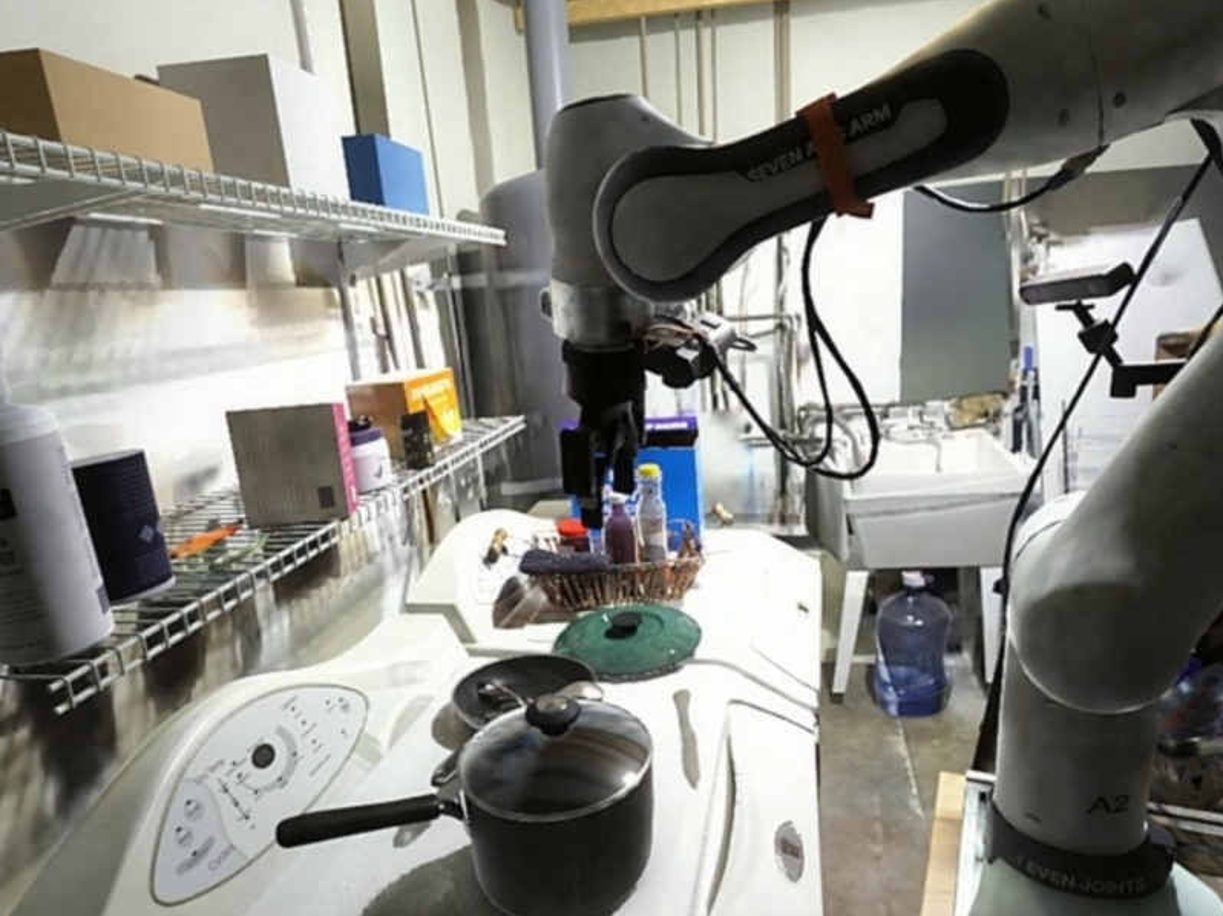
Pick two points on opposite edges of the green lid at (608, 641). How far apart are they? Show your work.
Actual span ≈ 24.0 cm
Edge pixels: (555, 646), (703, 634)
Span in the image = √((703 - 555)² + (646 - 634)²) = 148 px
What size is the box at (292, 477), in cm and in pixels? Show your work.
Actual span ≈ 14.5 cm
Edge pixels: (285, 406), (298, 522)
Span in the image = √((298 - 285)² + (522 - 406)²) = 117 px
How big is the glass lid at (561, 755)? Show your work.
Actual span ≈ 18.9 cm
Edge pixels: (467, 797), (641, 721)
Span in the image = √((641 - 467)² + (797 - 721)²) = 190 px
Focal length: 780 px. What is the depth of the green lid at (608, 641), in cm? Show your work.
Distance from the camera = focal length × actual span / span in the image = 780 × 24.0 / 148 = 126.5 cm
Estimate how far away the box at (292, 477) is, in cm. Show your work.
Distance from the camera = focal length × actual span / span in the image = 780 × 14.5 / 117 = 96.7 cm
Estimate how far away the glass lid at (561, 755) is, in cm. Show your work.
Distance from the camera = focal length × actual span / span in the image = 780 × 18.9 / 190 = 77.6 cm
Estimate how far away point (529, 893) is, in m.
0.709
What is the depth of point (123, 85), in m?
0.814
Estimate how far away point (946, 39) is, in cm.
45.9
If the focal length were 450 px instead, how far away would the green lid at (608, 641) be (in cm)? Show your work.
Distance from the camera = focal length × actual span / span in the image = 450 × 24.0 / 148 = 73.0 cm
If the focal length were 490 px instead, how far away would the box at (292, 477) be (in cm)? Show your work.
Distance from the camera = focal length × actual span / span in the image = 490 × 14.5 / 117 = 60.7 cm
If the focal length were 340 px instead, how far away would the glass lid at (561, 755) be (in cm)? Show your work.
Distance from the camera = focal length × actual span / span in the image = 340 × 18.9 / 190 = 33.8 cm
